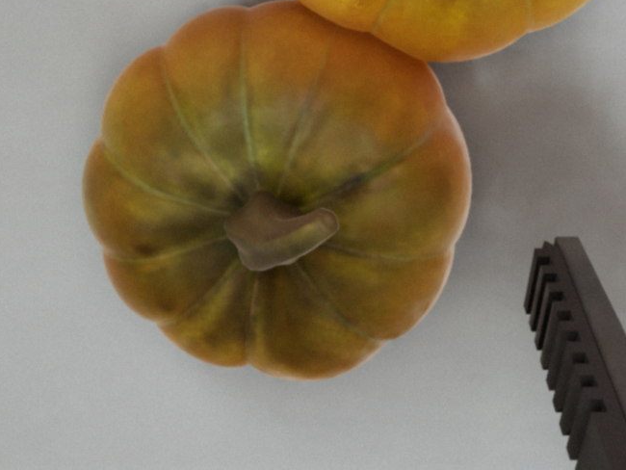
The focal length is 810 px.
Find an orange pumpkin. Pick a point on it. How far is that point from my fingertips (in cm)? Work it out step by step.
Where the fingertips would meet: at (246, 270), depth ~ 13.1 cm
Orange pumpkin: at (282, 256), depth ~ 13.7 cm
Forward = object depth - fingertip depth = 13.7 - 13.1 = 0.6 cm
Right of the fingertips ~ 0.6 cm
Down from the fingertips ~ -0.2 cm
Straight-line distance = sqrt(forward**2 + right**2 + down**2) = sqrt(0.6**2 + 0.6**2 + (-0.2)**2) = 0.9 cm
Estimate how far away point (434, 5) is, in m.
0.141
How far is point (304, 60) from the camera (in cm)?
14.8
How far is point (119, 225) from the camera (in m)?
0.154
